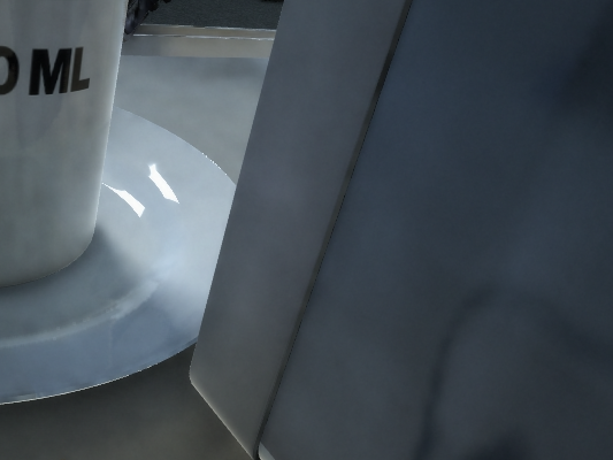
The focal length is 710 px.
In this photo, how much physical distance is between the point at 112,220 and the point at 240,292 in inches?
4.73

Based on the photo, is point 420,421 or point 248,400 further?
point 248,400

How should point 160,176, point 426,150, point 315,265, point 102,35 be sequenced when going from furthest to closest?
point 160,176 → point 102,35 → point 315,265 → point 426,150

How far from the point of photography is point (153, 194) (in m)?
0.270

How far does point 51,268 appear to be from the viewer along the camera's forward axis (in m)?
0.217

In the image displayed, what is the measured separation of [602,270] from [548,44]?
31 millimetres

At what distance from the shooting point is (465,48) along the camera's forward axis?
10.3 centimetres

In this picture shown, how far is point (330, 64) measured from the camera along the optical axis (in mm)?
123

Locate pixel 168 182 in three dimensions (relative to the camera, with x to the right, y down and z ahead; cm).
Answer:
(-5.3, -1.8, 27.5)

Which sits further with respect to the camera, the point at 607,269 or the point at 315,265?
the point at 315,265

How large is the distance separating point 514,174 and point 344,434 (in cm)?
6.1

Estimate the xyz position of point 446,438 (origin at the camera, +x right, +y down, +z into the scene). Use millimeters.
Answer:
(23, 34, 117)

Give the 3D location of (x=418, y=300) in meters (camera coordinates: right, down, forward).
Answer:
(0.018, 0.011, 0.116)

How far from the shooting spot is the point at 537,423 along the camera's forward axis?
0.345 feet

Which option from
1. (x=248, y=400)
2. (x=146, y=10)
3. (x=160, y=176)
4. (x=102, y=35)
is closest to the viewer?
(x=248, y=400)

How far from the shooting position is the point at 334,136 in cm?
12.5

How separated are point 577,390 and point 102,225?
18.9cm

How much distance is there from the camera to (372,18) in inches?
4.52

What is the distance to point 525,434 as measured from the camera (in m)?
0.107

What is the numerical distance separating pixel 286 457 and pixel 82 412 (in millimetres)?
65

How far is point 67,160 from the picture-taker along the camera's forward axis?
0.659ft

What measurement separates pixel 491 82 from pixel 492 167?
0.039 feet

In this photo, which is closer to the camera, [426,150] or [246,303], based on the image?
[426,150]
